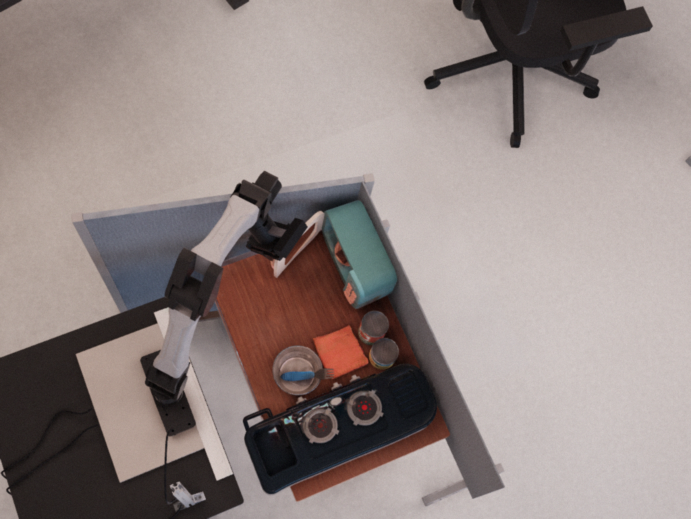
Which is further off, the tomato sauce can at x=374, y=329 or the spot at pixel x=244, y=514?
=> That would be the spot at pixel x=244, y=514.
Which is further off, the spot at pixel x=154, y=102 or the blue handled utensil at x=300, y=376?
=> That would be the spot at pixel x=154, y=102.
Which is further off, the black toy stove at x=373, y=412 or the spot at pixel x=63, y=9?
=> That would be the spot at pixel x=63, y=9.
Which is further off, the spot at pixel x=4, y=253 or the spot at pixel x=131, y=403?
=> That would be the spot at pixel x=4, y=253.
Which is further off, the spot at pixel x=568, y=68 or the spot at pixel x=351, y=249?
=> That would be the spot at pixel x=568, y=68.
